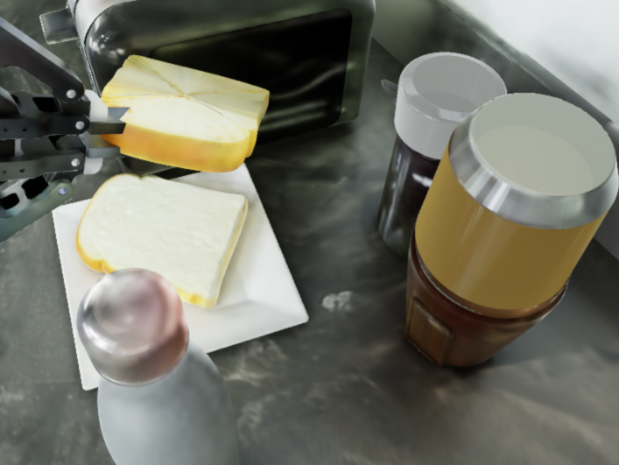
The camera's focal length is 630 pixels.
The silver water bottle at (172, 386) vs the brown container at (466, 341): is the first one nearer the camera? True or false? -> True.
The bread slice at (184, 114) vs the point at (289, 285): is the first one nearer the camera? True or false? -> True.
The point at (45, 204) vs the point at (555, 419): is the first one nearer the camera? True or false? -> True.
Say the depth of the point at (2, 313). Spell it out. -> Five hundred twenty-seven millimetres.
